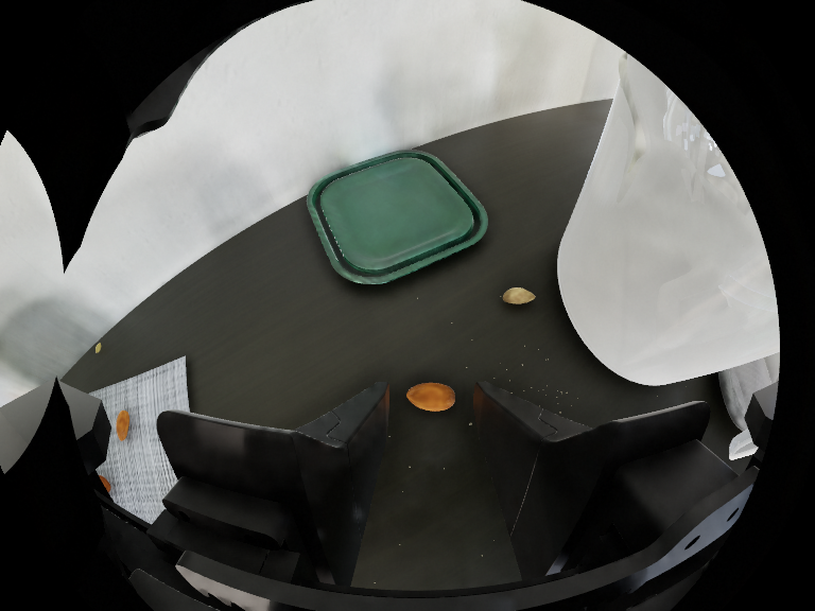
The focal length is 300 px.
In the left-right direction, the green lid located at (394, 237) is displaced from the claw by 1.7 cm left.
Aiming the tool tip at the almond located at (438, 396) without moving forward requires 0.3 cm right and 0.5 cm down.
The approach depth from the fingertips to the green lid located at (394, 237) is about 6.1 cm.
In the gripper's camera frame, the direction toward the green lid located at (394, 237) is up.
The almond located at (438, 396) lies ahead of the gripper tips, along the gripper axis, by 0.8 cm.
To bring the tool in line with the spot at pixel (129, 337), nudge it left.
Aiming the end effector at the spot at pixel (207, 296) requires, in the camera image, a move up.
